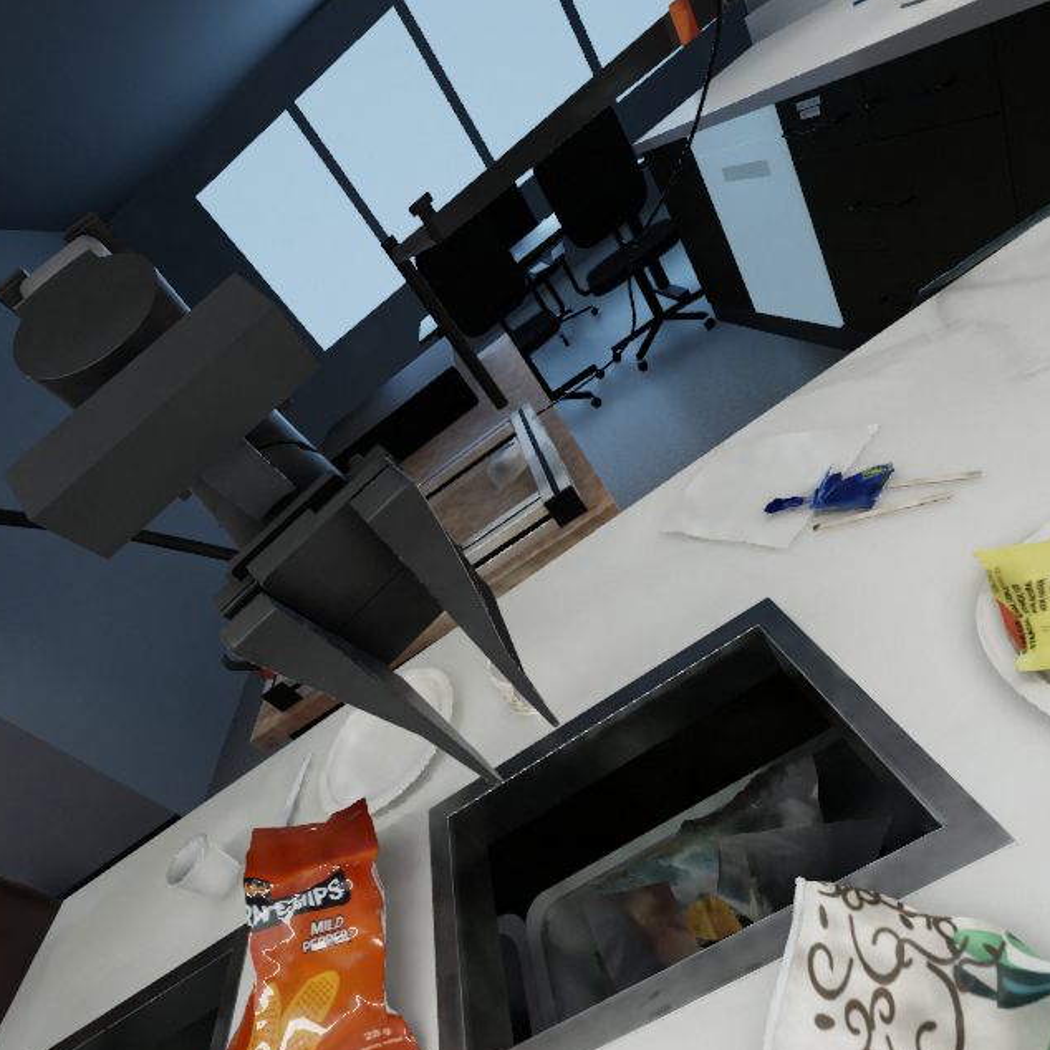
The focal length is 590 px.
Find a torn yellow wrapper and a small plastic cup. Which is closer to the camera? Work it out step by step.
Torn yellow wrapper: at (1049, 577), depth ~ 27.3 cm
Small plastic cup: at (206, 863), depth ~ 51.0 cm
Comparison: 27.3 < 51.0
Closer to the camera: torn yellow wrapper
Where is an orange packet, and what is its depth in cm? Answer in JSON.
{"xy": [302, 1042], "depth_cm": 31.1}
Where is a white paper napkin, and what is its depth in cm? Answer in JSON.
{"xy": [722, 514], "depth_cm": 47.0}
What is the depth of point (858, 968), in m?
0.204
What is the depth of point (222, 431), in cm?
18.1
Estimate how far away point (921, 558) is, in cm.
34.2
